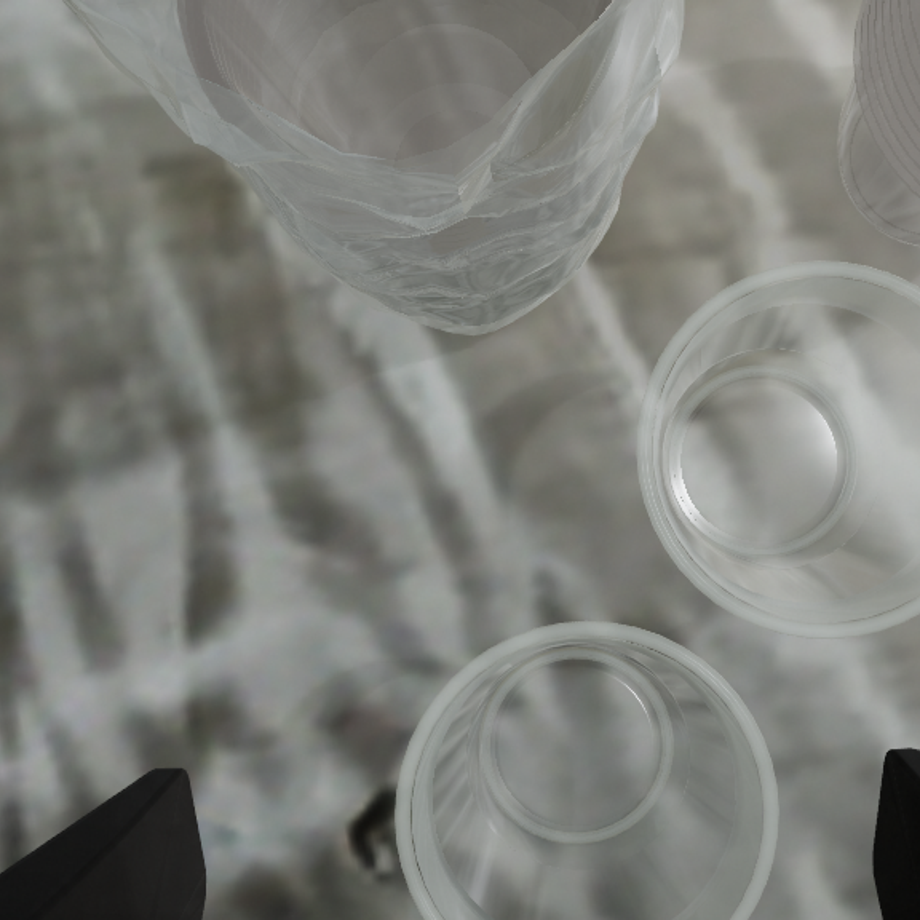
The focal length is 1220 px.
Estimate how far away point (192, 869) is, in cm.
10.8
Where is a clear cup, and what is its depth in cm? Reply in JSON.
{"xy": [580, 759], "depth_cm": 19.4}
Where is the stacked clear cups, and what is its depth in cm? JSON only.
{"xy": [567, 139], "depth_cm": 9.9}
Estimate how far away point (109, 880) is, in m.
0.088
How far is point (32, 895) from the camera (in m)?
0.080
